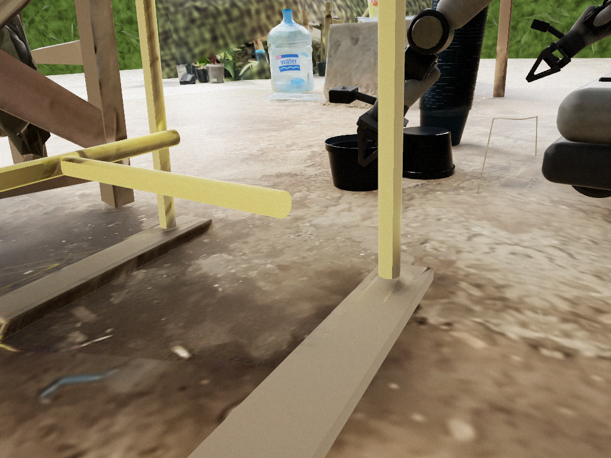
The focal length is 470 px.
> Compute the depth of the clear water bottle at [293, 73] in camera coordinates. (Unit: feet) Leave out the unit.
9
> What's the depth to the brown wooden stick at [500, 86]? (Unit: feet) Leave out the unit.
7
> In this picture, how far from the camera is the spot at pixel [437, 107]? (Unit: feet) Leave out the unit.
4
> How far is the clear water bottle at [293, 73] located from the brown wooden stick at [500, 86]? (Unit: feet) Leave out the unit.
4
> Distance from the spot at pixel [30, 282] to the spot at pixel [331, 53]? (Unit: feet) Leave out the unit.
6
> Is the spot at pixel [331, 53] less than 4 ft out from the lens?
No.
